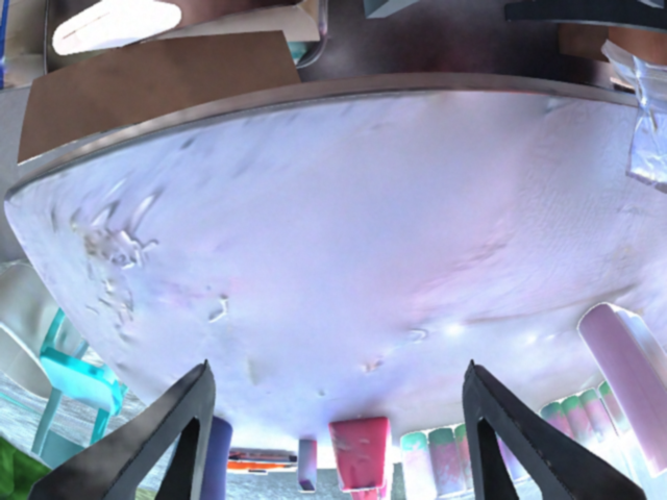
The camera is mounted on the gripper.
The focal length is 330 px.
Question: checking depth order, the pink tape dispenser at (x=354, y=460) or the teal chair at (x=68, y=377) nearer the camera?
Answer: pink tape dispenser

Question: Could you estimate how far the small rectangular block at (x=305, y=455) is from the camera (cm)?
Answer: 39.2

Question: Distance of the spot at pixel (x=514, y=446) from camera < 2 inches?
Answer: Nope.

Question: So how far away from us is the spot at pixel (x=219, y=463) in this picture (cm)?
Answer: 33.4

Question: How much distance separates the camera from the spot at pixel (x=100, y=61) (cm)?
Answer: 30.2

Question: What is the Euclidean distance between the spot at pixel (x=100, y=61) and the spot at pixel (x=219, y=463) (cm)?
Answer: 53.5

